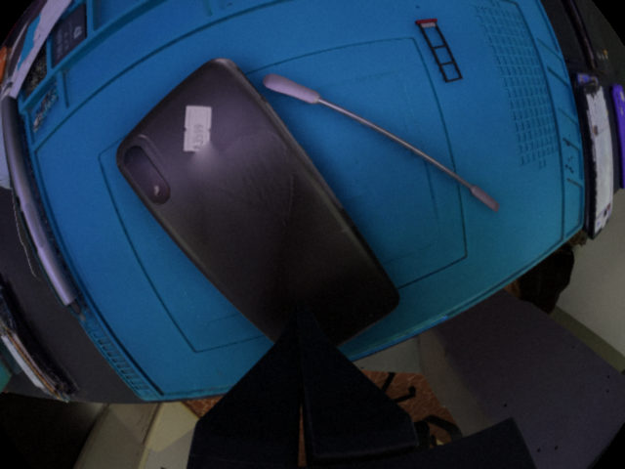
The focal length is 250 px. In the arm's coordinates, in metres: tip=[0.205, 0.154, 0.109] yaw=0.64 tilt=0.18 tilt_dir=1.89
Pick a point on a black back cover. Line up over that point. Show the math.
Black back cover: pixel (210, 196)
Where the gripper would land: (298, 296)
Gap right in the picture ≈ -0.040 m
Gap up in the picture ≈ 0.051 m
Picture right, in the arm's axes = (cos(yaw), sin(yaw)) = (cos(0.64), sin(0.64)) = (0.802, 0.597)
Picture up, in the arm's axes = (-sin(yaw), cos(yaw)) = (-0.597, 0.802)
Move = gap right * picture right + gap up * picture up = -0.040 * (0.802, 0.597) + 0.051 * (-0.597, 0.802) = (-0.063, 0.017) m
Target = tip + move = (0.205, 0.154) + (-0.063, 0.017) = (0.142, 0.171) m
Length of the move = sqrt((-0.063)^2 + 0.017^2) = 0.065 m
Lined up to begin with (within 0.02 m)? 0.065 >= 0.02, so no
